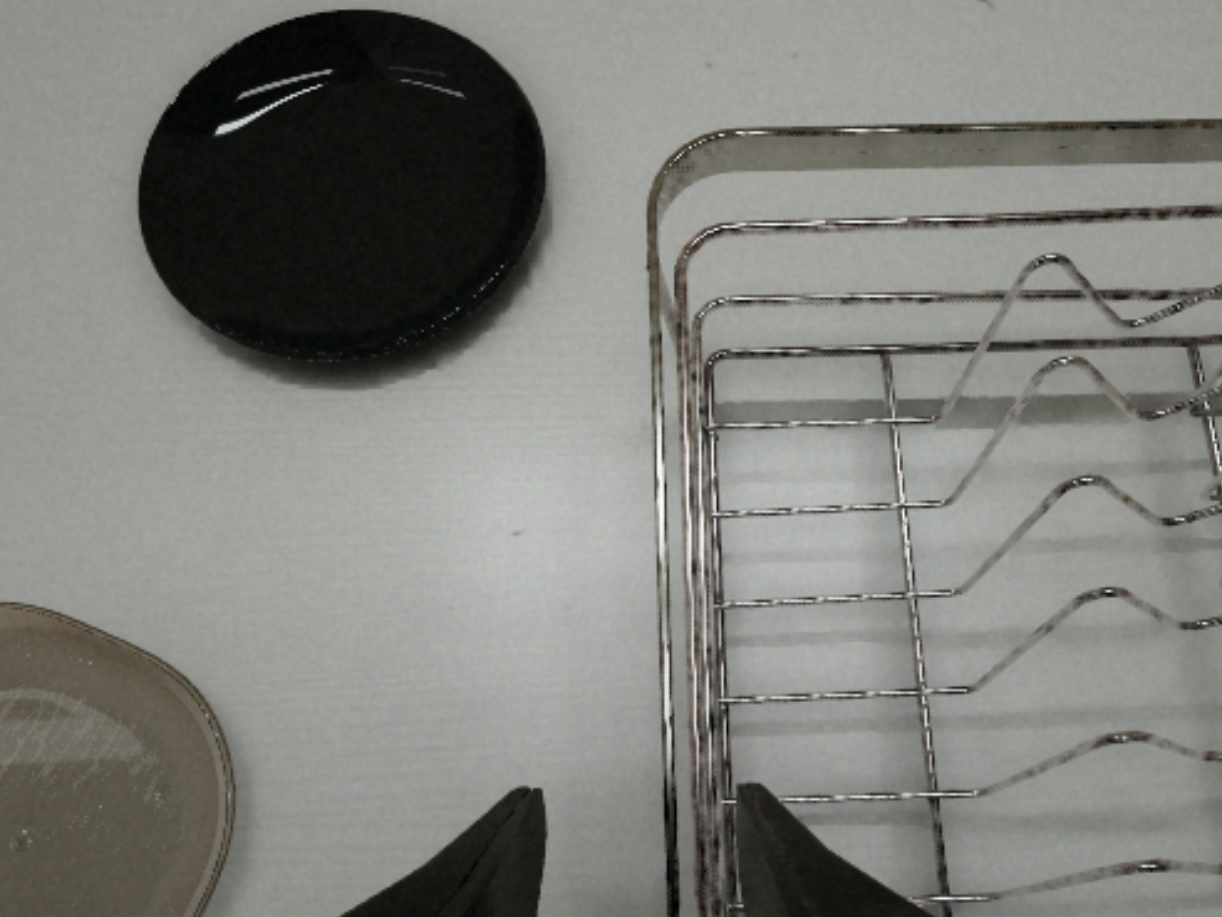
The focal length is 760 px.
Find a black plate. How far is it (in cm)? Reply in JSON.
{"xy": [316, 164], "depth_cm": 30.5}
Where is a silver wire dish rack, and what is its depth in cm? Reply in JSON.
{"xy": [734, 149], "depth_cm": 18.3}
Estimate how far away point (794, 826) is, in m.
0.114
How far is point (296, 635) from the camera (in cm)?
26.5
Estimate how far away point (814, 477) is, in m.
0.282
